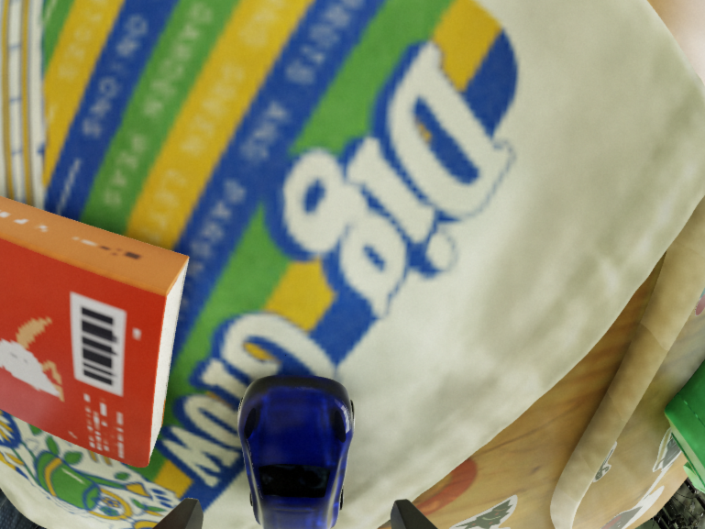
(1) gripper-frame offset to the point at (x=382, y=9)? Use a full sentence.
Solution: The gripper should go 1.9 cm to the right, 13.0 cm up and 1.8 cm forward.
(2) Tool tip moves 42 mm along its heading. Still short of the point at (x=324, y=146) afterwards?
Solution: no
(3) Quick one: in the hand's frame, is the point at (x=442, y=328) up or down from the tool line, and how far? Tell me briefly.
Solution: The gripper should go 5.2 cm up.
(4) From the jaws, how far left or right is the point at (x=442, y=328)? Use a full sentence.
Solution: To be in line with the point at (x=442, y=328), the fingertips should slide 4.0 cm to the right.
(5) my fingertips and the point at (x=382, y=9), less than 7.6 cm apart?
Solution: no
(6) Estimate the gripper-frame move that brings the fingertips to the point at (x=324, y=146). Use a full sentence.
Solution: You'd move 0.7 cm to the right, 9.8 cm up and 2.1 cm forward.
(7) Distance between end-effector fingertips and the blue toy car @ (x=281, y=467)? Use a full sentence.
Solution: Right now, the blue toy car @ (x=281, y=467) is 1.6 cm from the gripper tips.
